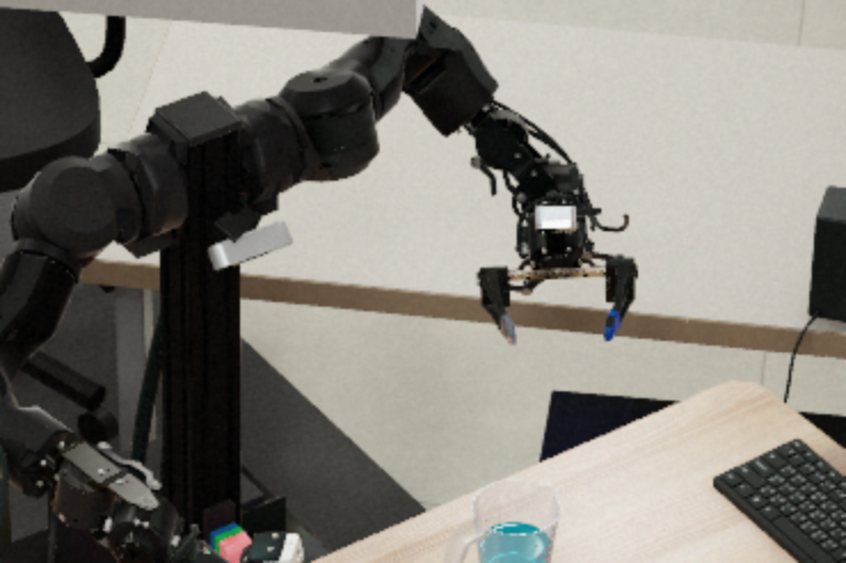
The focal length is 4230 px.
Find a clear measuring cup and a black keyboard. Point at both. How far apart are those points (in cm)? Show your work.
Clear measuring cup: at (517, 516), depth ≈ 445.6 cm
Black keyboard: at (810, 506), depth ≈ 450.4 cm
Offset in the image plane ≈ 31.5 cm
Depth offset = 450.4 - 445.6 = 4.8 cm
Straight-line distance = √(offset in the image plane² + depth offset²) = √(31.5² + 4.8²) = 31.9 cm
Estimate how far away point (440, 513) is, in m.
4.530
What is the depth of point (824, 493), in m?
4.522
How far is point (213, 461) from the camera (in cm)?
439.9
